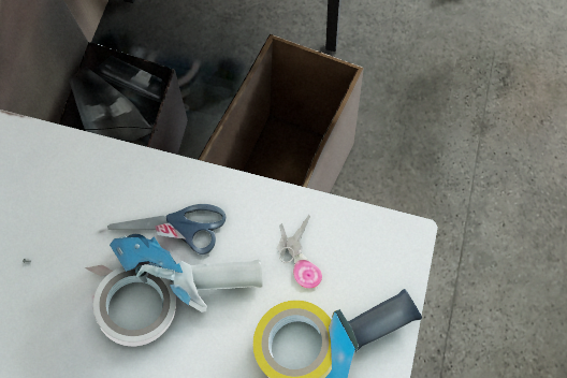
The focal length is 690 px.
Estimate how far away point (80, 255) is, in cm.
103.7
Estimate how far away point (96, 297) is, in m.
0.968
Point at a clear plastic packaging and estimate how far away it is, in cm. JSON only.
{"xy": [115, 70], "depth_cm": 164.8}
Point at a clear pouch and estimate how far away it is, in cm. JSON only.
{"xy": [100, 105], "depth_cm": 160.5}
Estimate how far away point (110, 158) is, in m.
1.087
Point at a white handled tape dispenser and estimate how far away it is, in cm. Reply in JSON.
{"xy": [187, 277], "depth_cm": 98.6}
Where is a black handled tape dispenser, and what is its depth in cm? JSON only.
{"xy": [343, 333], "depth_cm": 98.0}
